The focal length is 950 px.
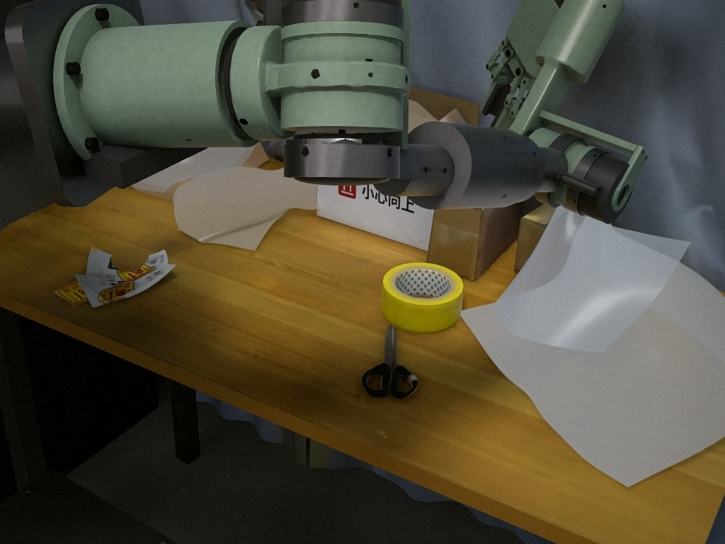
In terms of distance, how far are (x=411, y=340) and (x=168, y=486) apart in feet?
3.258

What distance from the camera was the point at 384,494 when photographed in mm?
2073

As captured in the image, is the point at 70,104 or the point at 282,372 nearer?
the point at 70,104

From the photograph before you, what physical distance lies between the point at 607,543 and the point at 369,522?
41.97 inches

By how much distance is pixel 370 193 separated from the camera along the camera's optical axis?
1.499 meters

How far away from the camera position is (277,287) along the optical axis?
4.567 ft

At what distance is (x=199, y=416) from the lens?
7.447 ft

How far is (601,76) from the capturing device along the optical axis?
4.457ft

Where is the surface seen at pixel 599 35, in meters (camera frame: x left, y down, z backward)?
(-0.250, -0.250, -1.005)

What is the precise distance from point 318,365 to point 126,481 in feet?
3.338

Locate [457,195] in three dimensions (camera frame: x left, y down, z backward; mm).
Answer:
(-78, -63, -785)

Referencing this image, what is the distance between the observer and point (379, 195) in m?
1.490

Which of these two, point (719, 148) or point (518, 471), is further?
point (719, 148)

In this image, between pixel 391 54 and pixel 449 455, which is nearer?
pixel 391 54

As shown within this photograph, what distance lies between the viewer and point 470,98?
1.495 metres

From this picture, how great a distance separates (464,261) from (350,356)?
263mm

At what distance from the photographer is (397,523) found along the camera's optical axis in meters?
2.001
